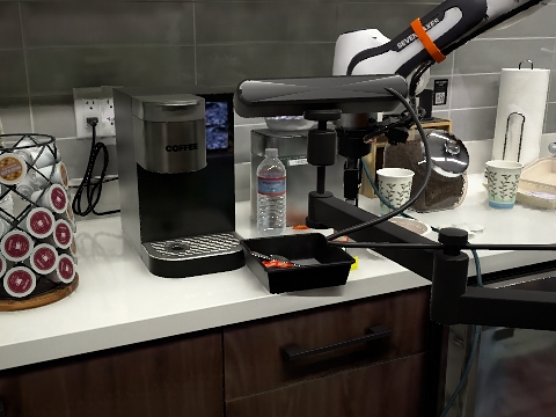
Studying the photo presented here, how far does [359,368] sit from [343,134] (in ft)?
1.499

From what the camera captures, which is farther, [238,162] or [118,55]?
[238,162]

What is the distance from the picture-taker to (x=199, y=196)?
129.7cm

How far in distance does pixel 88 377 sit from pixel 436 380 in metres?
0.714

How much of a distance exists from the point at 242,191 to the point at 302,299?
61.5cm

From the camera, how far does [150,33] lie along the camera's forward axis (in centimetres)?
152.5

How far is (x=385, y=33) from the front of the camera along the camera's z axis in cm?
181.2

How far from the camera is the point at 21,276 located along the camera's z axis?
3.403 ft

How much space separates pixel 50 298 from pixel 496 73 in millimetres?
1537

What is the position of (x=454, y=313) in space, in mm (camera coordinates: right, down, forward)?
(134, 80, 494)

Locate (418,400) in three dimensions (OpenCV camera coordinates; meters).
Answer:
(0.294, 0.401, 1.356)

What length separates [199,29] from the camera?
1577 mm

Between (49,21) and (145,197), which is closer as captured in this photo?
(145,197)

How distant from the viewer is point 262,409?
3.887 ft

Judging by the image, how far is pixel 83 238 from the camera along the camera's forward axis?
142.2 centimetres

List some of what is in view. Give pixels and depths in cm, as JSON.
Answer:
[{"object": "paper towel roll", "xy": [526, 88], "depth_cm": 187.4}, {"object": "black tray", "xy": [316, 273], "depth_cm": 113.7}, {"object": "drip tray", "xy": [188, 264], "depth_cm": 119.1}, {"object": "coffee machine", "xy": [190, 138], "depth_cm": 113.1}, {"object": "round silver lid", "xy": [447, 148], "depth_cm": 156.5}]

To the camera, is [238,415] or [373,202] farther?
[373,202]

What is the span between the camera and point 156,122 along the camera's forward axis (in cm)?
111.2
